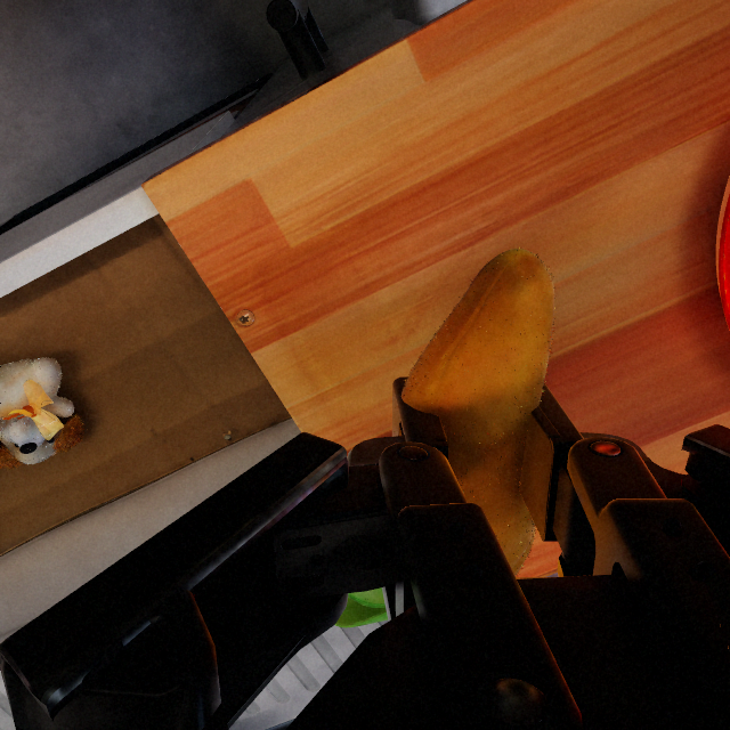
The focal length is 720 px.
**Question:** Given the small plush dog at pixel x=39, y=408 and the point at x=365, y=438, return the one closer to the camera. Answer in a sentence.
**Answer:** Of the small plush dog at pixel x=39, y=408 and the point at x=365, y=438, the camera is closer to the point at x=365, y=438.

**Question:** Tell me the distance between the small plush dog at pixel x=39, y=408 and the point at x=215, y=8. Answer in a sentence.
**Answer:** The small plush dog at pixel x=39, y=408 and the point at x=215, y=8 sit about 537 mm from each other.

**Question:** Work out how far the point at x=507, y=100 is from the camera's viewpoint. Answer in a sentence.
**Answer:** In this image, the depth of the point at x=507, y=100 is roughly 247 mm.

